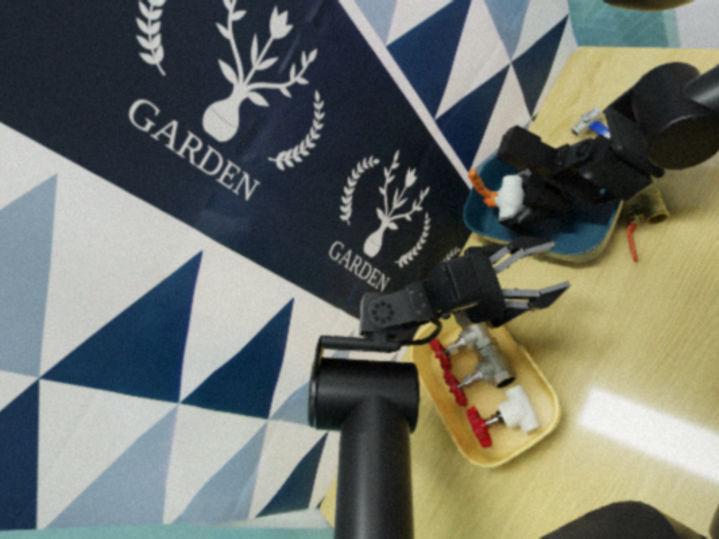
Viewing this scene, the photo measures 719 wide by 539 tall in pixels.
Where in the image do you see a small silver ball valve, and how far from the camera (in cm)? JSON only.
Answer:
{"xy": [582, 130], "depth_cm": 82.3}

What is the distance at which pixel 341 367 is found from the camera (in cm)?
51.4

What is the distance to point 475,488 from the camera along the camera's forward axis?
72.6cm

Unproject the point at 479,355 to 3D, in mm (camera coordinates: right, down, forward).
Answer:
(194, 138, 760)

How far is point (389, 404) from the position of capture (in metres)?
0.49

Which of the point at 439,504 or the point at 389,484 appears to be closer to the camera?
the point at 389,484

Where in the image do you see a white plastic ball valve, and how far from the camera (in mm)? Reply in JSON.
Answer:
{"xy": [502, 197], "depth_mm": 800}

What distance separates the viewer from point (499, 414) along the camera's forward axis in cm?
70.9

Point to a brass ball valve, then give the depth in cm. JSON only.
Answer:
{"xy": [646, 201], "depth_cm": 70.8}

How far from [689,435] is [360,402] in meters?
0.44

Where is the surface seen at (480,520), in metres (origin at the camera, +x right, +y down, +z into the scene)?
(0.182, 0.375, 0.705)

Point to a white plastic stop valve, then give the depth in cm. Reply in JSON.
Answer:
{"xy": [524, 408], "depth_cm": 69.4}

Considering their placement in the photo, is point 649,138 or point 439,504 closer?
point 649,138

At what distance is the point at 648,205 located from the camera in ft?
2.31

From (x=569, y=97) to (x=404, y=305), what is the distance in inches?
24.71

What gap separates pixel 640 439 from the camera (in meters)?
0.63

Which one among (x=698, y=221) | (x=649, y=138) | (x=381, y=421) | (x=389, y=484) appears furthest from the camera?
(x=698, y=221)

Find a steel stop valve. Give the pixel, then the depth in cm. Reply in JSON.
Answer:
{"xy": [482, 336], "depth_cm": 76.6}

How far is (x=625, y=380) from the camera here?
26.19 inches

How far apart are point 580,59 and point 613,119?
365mm

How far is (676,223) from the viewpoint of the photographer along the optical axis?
2.302 ft

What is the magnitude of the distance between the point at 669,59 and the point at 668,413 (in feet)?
1.92
